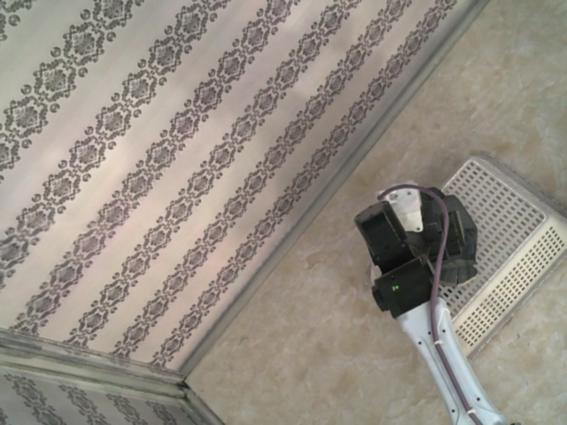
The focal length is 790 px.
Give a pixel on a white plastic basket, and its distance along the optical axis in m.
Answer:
(551, 205), 1.446 m

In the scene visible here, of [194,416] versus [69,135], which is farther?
[194,416]

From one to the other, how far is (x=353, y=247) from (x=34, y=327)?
0.635 metres

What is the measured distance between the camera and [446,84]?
5.264 ft

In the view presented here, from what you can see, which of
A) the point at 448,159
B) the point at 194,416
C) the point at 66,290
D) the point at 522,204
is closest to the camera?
the point at 66,290

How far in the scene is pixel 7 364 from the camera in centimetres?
122.7

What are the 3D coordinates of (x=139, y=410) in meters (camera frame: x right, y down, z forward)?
(-0.269, 0.371, 1.478)

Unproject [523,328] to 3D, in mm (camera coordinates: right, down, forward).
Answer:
(425, 207, 1402)

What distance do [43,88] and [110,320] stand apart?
0.521m

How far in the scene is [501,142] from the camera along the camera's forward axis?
1.521 metres

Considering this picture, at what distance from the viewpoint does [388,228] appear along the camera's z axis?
107.6 cm

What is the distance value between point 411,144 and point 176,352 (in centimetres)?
63.8

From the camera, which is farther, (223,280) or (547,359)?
(223,280)

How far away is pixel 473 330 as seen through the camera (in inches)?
56.48

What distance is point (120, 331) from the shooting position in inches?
56.38

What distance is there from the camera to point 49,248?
1.176 meters

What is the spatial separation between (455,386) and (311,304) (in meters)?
0.621

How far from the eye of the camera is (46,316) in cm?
125.8
